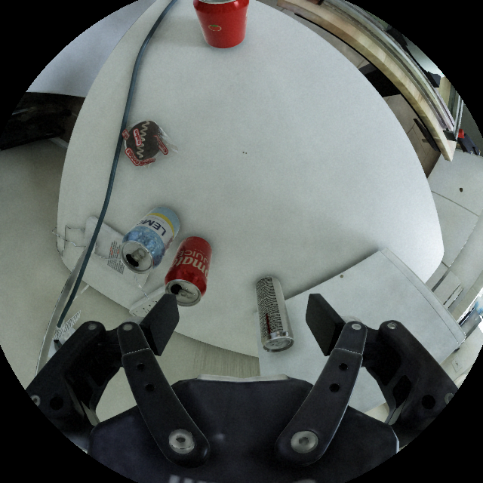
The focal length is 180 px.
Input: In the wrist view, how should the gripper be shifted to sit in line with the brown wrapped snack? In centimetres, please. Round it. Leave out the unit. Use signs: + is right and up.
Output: (-14, +16)
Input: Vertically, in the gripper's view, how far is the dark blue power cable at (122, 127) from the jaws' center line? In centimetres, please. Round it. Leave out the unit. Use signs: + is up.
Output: +21
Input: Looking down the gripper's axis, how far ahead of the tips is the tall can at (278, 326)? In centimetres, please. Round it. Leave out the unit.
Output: 13
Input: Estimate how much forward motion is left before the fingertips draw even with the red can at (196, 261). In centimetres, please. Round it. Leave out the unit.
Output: 14
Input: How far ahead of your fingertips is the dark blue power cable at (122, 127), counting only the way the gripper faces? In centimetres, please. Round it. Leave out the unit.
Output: 13
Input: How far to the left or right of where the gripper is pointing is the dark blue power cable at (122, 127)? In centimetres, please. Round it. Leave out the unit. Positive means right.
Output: -19
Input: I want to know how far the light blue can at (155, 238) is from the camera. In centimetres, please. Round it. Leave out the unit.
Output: 22
